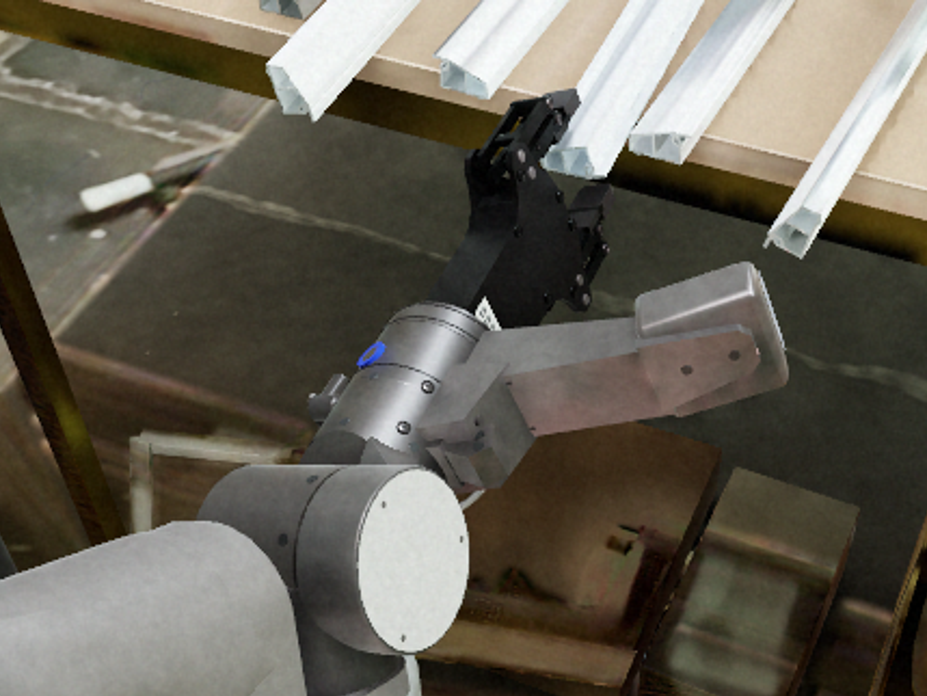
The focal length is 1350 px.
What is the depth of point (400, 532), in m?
0.467
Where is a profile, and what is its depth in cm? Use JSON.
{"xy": [489, 55], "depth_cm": 70.1}
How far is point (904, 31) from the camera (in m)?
0.696
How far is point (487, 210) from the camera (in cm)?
59.4
